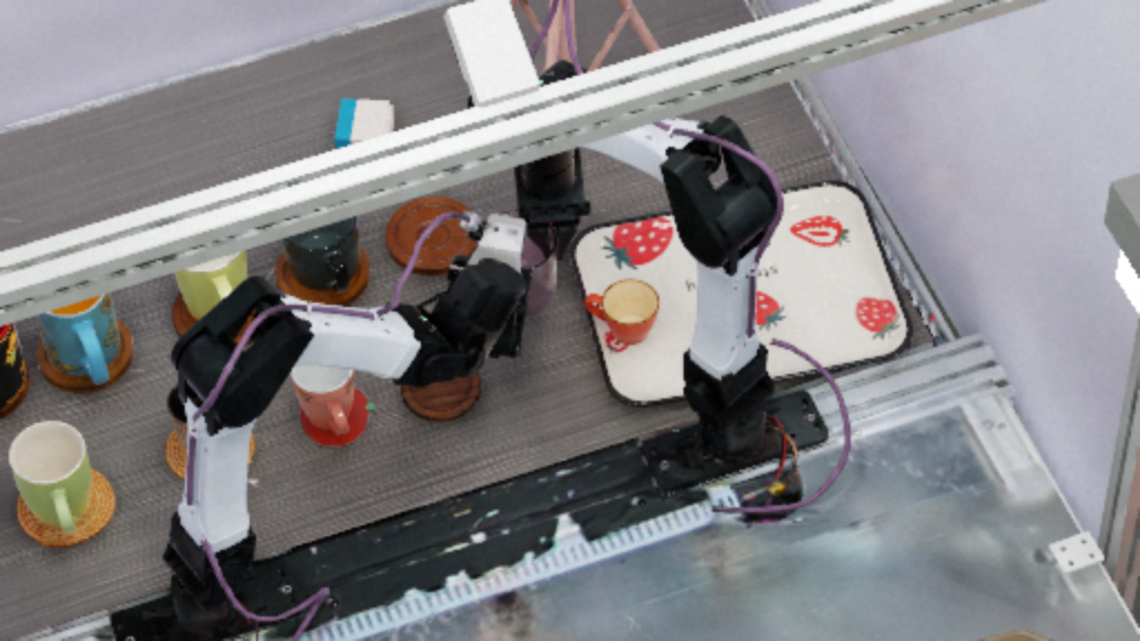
**For a 20 cm opening, is the light green cup seen at 43,452 narrow enough?
A. No B. Yes**
B

**What is the depth value of the light green cup seen at 43,452?
A. 205 cm B. 70 cm C. 349 cm D. 120 cm**
C

**How far from the pink stand seen at 626,5 is the light green cup seen at 43,452?
A. 86 cm B. 39 cm**
A

